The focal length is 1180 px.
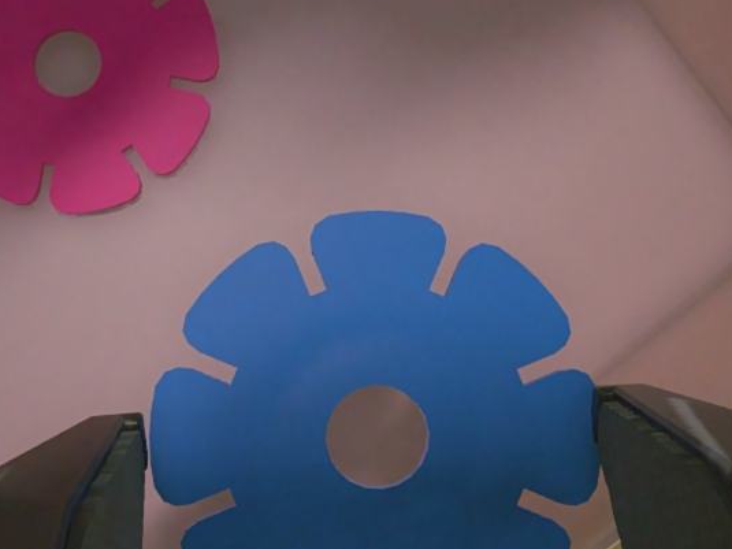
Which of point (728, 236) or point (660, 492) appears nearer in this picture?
point (660, 492)

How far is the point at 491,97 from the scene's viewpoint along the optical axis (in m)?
0.169

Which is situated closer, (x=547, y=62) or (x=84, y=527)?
(x=84, y=527)

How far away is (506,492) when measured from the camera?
109 millimetres

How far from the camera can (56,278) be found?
16.4 cm

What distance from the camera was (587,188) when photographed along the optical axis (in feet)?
0.555

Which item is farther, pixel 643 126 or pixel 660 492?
pixel 643 126

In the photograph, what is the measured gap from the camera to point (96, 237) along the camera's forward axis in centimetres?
16.5

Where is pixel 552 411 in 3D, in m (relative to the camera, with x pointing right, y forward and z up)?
(0.017, 0.110, -0.013)

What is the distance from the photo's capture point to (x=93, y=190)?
163 mm

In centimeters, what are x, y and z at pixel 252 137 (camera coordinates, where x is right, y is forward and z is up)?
(-1.6, 16.7, 1.9)

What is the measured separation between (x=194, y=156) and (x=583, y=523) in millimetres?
74

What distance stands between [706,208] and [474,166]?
3.4 cm

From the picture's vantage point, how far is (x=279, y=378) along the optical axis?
0.355 feet

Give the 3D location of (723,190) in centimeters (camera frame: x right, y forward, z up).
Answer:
(5.1, 17.0, 1.2)

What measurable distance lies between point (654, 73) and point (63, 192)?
0.280 ft

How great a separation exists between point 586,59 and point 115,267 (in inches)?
2.88

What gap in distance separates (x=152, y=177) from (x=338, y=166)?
2.6 cm

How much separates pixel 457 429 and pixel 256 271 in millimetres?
24

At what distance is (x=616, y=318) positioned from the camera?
16.9 cm

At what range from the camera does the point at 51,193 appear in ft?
0.534
